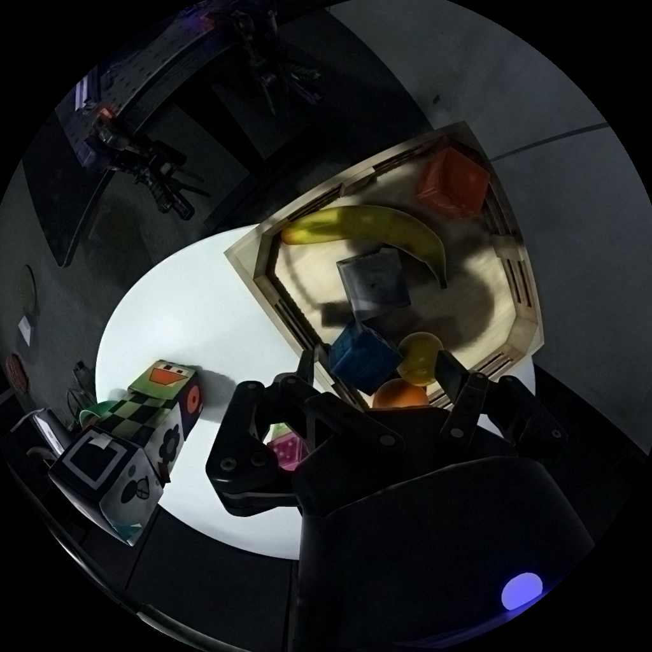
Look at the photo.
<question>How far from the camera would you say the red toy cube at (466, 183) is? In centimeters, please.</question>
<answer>17.4</answer>
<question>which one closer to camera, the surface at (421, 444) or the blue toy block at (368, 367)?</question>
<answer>surface at (421, 444)</answer>
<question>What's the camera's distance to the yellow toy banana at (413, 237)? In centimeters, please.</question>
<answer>20.7</answer>
